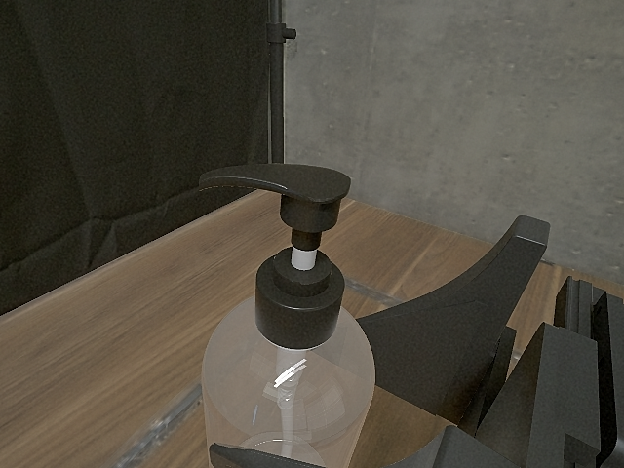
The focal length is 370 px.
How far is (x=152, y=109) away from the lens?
19.77 inches

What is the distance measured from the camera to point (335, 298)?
119 millimetres

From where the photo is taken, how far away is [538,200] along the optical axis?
0.54 m

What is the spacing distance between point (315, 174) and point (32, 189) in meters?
0.44

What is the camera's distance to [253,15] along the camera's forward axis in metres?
0.60

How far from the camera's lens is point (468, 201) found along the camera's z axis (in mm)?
595

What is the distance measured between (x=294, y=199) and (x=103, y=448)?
319mm

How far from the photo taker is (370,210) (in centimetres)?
67.6

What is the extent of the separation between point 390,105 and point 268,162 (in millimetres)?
310

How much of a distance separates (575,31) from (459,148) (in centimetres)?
19.0

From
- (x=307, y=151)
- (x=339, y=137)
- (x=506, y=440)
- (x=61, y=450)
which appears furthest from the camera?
(x=307, y=151)

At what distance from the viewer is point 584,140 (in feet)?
1.57

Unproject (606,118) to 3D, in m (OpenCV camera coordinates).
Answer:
(0.363, -0.142, 0.456)

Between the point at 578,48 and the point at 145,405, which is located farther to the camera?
the point at 578,48

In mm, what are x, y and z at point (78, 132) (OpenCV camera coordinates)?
(-276, -120, 438)

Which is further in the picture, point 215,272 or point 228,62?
point 228,62

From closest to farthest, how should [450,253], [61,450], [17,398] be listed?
[61,450] → [17,398] → [450,253]

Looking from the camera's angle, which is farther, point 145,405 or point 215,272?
point 215,272

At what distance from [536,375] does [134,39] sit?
53.2 centimetres

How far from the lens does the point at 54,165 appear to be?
42.4cm

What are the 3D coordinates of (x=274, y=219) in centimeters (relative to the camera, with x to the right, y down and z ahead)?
(-6.4, -2.4, 63.2)

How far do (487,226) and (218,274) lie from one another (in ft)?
1.39

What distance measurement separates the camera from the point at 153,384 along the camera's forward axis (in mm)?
354
